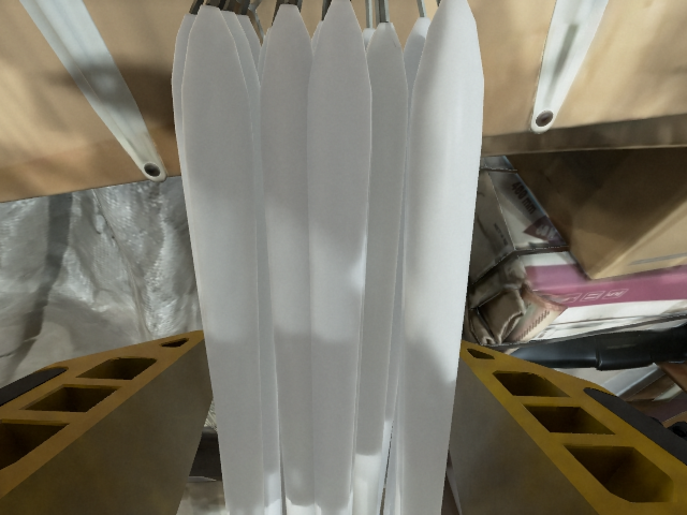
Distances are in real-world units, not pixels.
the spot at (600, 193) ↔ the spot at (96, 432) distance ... 21.8 inches
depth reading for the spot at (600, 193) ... 17.1 inches
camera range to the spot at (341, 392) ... 2.5 inches
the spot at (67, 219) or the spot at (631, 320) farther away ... the spot at (631, 320)
